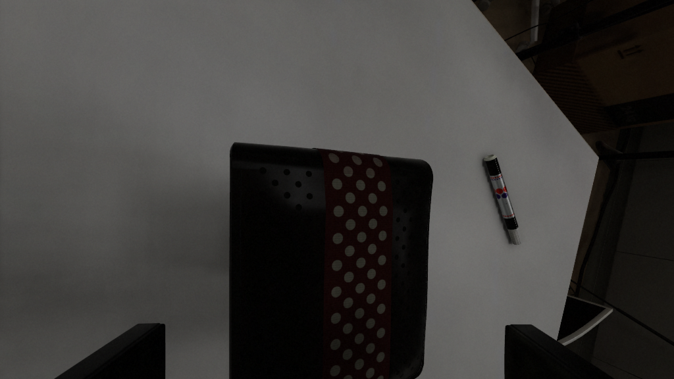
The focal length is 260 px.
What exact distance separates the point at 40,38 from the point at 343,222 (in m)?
0.237

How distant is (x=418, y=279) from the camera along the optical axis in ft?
0.390

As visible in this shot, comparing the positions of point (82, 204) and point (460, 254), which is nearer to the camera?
point (82, 204)

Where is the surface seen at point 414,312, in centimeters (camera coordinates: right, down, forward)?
(3.5, 5.6, 11.7)

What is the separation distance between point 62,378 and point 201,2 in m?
0.255

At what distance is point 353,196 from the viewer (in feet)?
0.318

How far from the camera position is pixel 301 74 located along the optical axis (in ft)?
0.813

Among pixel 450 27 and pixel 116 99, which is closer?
pixel 116 99

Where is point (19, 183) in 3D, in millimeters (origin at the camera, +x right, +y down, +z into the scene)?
(-203, -4, 165)

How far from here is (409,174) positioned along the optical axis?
0.365 feet

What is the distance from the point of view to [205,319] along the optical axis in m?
0.212

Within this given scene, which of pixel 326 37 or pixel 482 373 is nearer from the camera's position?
pixel 326 37

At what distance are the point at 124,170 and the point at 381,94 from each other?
0.247 metres

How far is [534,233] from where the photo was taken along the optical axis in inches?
16.86

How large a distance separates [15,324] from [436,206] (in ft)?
1.228

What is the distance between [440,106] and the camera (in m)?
0.330

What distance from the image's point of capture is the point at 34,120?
16.8cm
